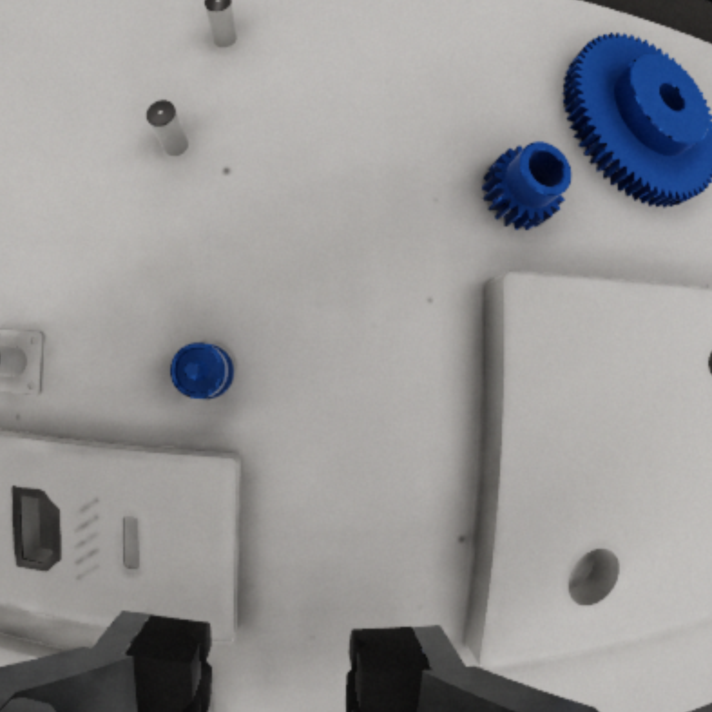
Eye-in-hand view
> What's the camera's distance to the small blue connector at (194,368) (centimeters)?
roughly 11.0 cm
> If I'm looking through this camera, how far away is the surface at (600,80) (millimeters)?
roughly 140 mm
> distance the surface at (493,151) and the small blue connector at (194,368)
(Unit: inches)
roughly 4.1 in
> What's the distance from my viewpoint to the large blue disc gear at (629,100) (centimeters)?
roughly 13.3 cm
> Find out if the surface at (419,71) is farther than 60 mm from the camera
yes
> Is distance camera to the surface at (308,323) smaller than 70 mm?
no
